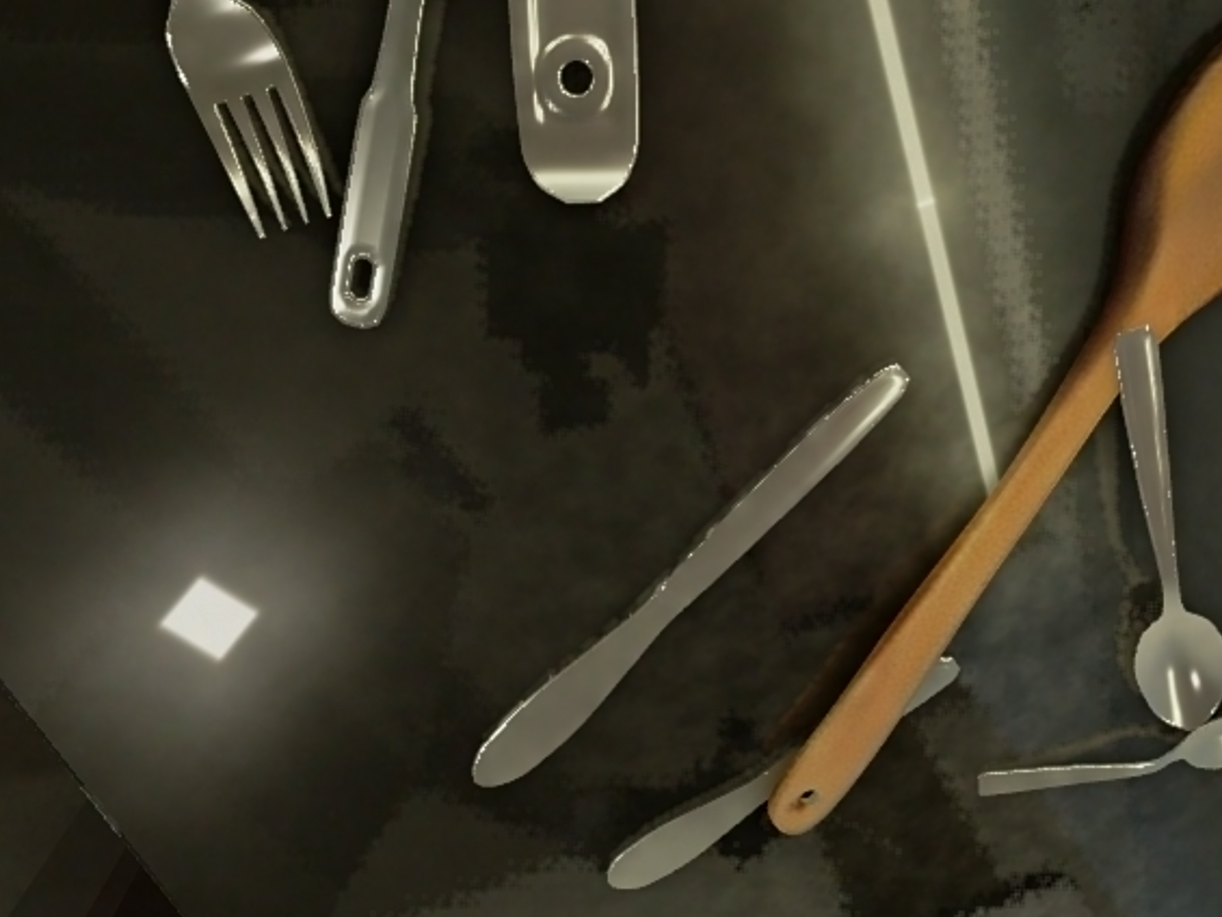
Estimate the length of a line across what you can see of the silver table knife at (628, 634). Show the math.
Actual size: about 19.0 cm
Edge pixels: (479, 784), (898, 365)
Apparent size = sqrt((898 - 479)^2 + (784 - 365)^2) = 593 px
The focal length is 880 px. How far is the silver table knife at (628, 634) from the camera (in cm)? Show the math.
Distance from the camera = focal length * actual size / apparent size = 880 * 19.0 / 593 = 28.2 cm
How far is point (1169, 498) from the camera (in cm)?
27.8
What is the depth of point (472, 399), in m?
0.245
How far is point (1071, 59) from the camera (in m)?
0.242
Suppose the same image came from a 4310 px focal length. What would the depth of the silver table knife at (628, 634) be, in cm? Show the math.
Distance from the camera = focal length * actual size / apparent size = 4310 * 19.0 / 593 = 138.1 cm
